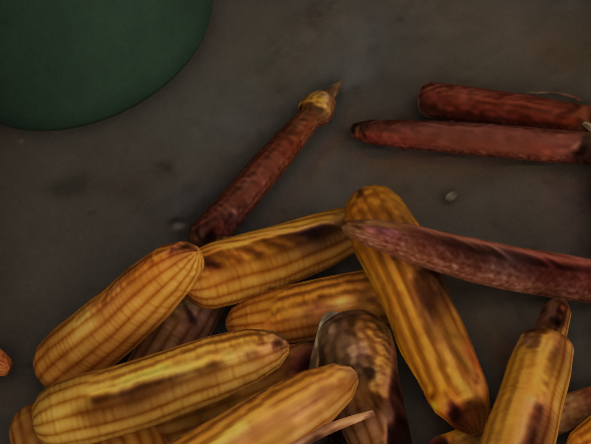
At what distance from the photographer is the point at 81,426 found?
3.898 ft

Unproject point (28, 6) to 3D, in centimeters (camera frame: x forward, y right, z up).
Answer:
(134.6, -19.7, 15.9)

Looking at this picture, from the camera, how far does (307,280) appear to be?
1.275 m

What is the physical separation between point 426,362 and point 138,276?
0.669 feet

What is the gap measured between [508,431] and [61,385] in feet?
0.969

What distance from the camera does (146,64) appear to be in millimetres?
1447

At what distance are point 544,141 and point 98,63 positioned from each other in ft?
1.159

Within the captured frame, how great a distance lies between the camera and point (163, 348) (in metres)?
1.262

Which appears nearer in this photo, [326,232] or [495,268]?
[495,268]

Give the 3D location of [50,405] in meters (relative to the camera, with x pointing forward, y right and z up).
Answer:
(1.190, -0.160, -0.119)

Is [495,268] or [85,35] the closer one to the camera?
[495,268]

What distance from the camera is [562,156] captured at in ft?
4.326

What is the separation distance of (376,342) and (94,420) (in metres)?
0.193

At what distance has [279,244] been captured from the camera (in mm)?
1277

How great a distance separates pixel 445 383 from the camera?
1171 millimetres

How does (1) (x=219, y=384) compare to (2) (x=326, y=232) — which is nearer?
(1) (x=219, y=384)

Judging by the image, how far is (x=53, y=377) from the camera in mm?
1277
